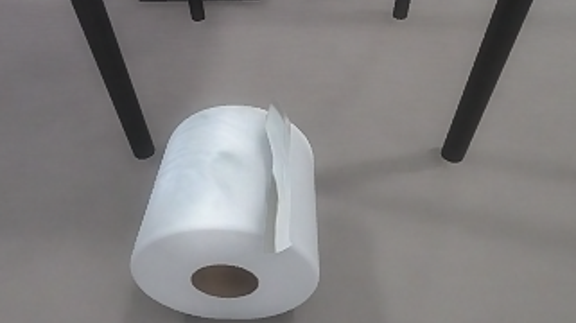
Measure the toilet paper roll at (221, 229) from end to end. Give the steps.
True span ≈ 14.7 cm
Opposite edges: (215, 107), (227, 319)
Apparent span = sqrt((227 - 215)^2 + (319 - 107)^2) = 212 px
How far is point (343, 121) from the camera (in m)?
0.429
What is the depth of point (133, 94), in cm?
35.0
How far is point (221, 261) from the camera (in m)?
0.224
